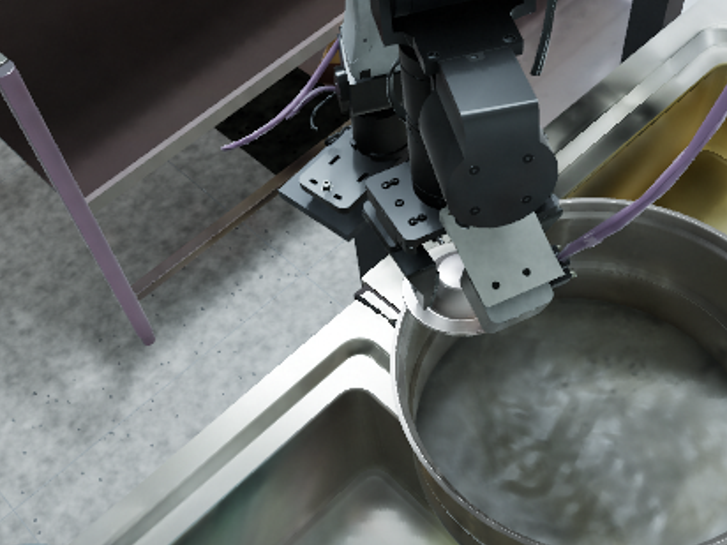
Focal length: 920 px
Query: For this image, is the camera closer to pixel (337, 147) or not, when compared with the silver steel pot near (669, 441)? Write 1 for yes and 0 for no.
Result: 0
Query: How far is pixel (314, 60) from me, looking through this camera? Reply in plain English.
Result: 2496 millimetres.
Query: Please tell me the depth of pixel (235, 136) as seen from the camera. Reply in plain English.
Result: 2361 millimetres, roughly.
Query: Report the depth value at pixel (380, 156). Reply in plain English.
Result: Depth: 970 millimetres.
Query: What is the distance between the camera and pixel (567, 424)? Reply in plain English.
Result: It's 807 millimetres away.
